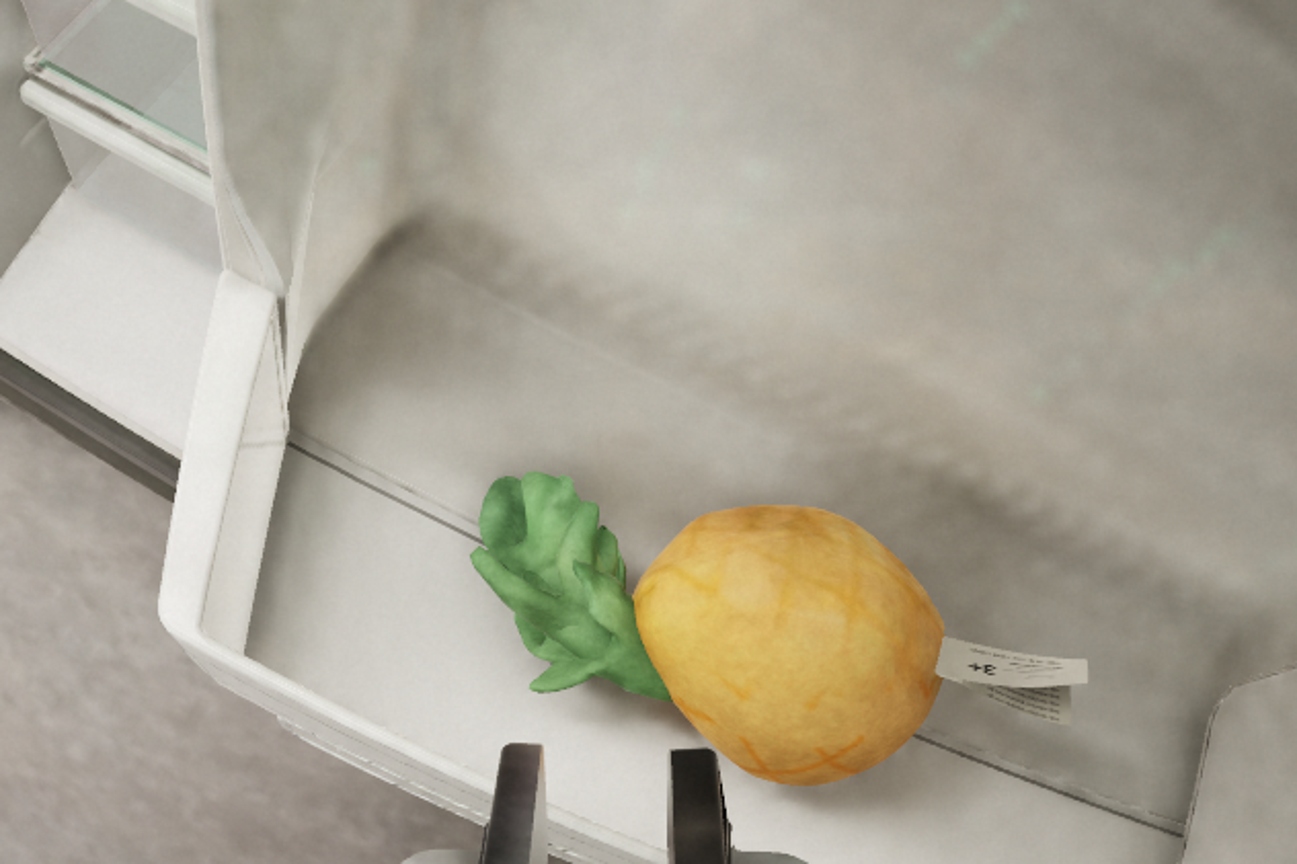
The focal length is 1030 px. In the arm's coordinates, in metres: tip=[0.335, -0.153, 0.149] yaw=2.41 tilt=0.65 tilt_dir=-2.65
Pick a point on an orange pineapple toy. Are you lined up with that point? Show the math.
Orange pineapple toy: at (750, 614)
Going straight down, the gripper lands at: (538, 801)
Offset right in the picture ≈ 0.058 m
Offset up in the picture ≈ 0.049 m
Picture right, in the arm's axes = (cos(yaw), sin(yaw)) = (cos(2.41), sin(2.41)) = (-0.744, 0.668)
Picture up, in the arm's axes = (-sin(yaw), cos(yaw)) = (-0.668, -0.744)
Move = offset right * picture right + offset up * picture up = 0.058 * (-0.744, 0.668) + 0.049 * (-0.668, -0.744) = (-0.076, 0.002) m
Goal = tip + move = (0.335, -0.153) + (-0.076, 0.002) = (0.259, -0.151) m
Distance to move = sqrt((-0.076)^2 + 0.002^2) = 0.076 m
Lined up (within 0.02 m)? 0.076 >= 0.02, so no
